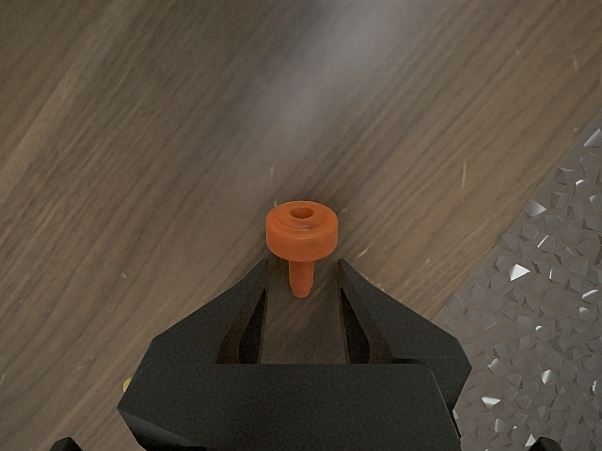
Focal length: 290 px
The actual distance between the orange toy seen at (285, 230) and the spot at pixel (87, 291) is close to 127 mm.
The orange toy seen at (285, 230) is at a depth of 124 mm.
The range from the camera to the spot at pixel (189, 16) is 134 mm.
Depth comparison of the spot at pixel (236, 3) and the spot at pixel (87, 291): the farther is the spot at pixel (87, 291).
The distance from the camera to the spot at pixel (516, 25) is 133 mm.
